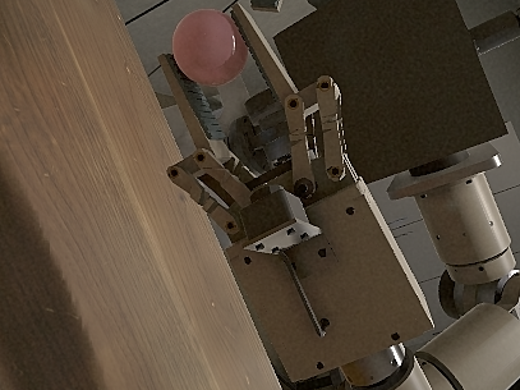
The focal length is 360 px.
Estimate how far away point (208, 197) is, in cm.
19.7
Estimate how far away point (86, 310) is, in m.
0.24
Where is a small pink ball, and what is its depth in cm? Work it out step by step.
Position in the image: (197, 47)
Edge pixels: (176, 64), (238, 33)
Apparent size = sqrt((238 - 176)**2 + (64 - 33)**2) = 69 px
Real size ~ 3.8 cm
Depth = focal length * real size / apparent size = 360 * 3.8 / 69 = 19.8 cm
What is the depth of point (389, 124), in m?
0.55
